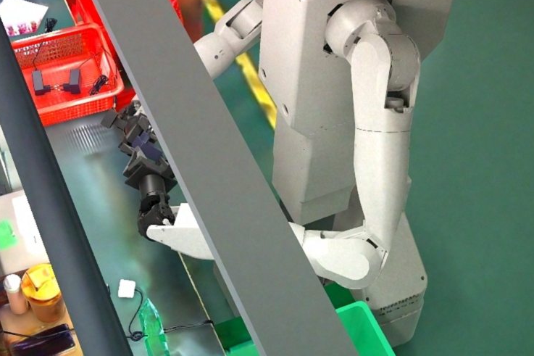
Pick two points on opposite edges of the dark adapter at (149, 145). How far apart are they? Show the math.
Physical size ≈ 6.9 cm
Endpoints: (140, 135), (159, 157)
Size in pixels = √((159 − 140)² + (157 − 135)²) = 29 px
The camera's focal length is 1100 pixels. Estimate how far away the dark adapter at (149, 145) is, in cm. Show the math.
Distance = focal length × physical size ÷ size in pixels = 1100 × 6.9 ÷ 29 = 261.7 cm
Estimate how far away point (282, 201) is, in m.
2.977
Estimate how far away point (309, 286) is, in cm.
145.4
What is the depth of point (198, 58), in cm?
171.1
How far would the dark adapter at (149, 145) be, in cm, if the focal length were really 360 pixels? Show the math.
Distance = focal length × physical size ÷ size in pixels = 360 × 6.9 ÷ 29 = 85.7 cm
